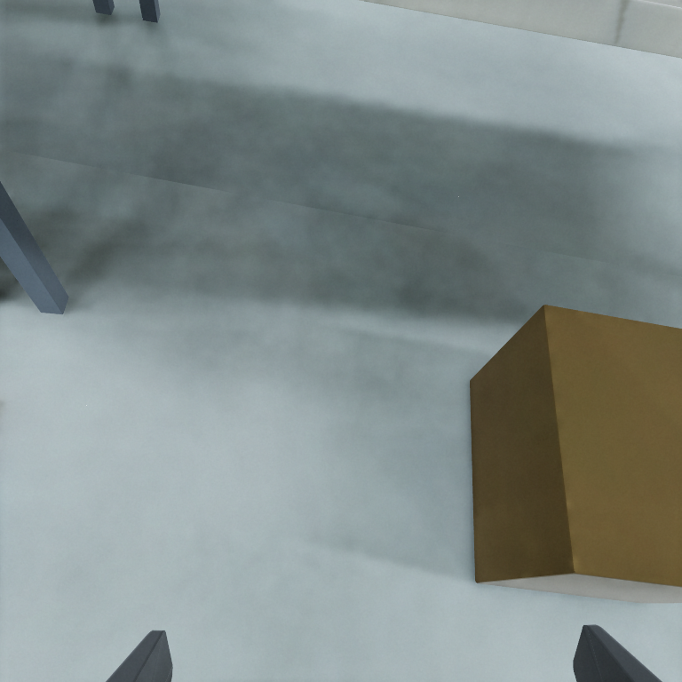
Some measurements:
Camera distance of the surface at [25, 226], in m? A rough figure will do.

0.76 m

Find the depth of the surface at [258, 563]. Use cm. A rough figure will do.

78 cm

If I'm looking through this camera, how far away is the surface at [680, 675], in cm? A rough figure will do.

80 cm

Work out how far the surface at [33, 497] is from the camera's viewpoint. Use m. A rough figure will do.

0.77 m

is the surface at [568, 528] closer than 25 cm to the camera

no

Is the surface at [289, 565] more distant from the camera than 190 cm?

no

